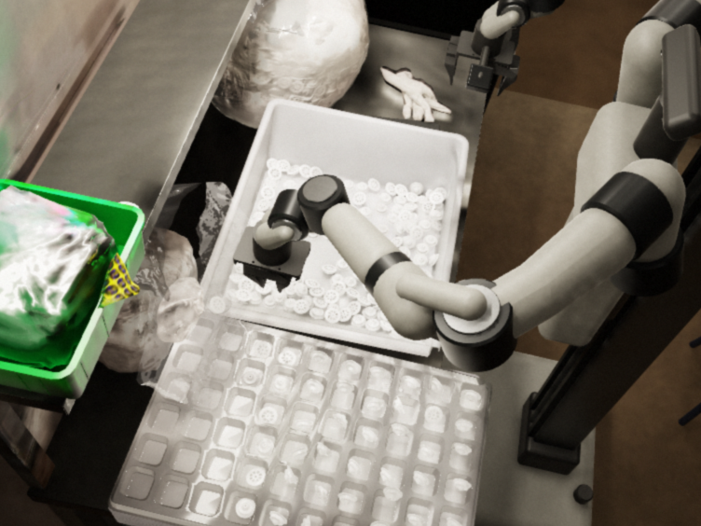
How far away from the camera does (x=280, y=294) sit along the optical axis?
1341mm

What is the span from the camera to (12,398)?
823 mm

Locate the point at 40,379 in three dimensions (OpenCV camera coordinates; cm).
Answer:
(-30.9, 11.6, 77.3)

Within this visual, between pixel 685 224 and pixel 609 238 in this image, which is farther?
pixel 685 224

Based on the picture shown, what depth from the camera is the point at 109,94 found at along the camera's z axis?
3.497ft

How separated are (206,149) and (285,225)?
2.005ft

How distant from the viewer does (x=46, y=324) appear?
766 millimetres

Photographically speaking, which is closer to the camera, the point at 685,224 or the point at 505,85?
the point at 685,224

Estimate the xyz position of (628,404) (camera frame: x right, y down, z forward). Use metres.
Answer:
(0.792, 0.402, 2.092)

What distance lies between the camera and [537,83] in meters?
2.815

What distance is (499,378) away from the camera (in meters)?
1.886

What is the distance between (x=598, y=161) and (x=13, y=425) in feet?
2.786

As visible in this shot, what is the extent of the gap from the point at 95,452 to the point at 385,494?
461 mm

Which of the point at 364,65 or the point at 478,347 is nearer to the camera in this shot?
the point at 478,347

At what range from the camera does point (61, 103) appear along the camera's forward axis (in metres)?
1.062

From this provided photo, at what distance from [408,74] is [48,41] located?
2.874 ft

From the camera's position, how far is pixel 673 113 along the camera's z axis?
2.782 feet
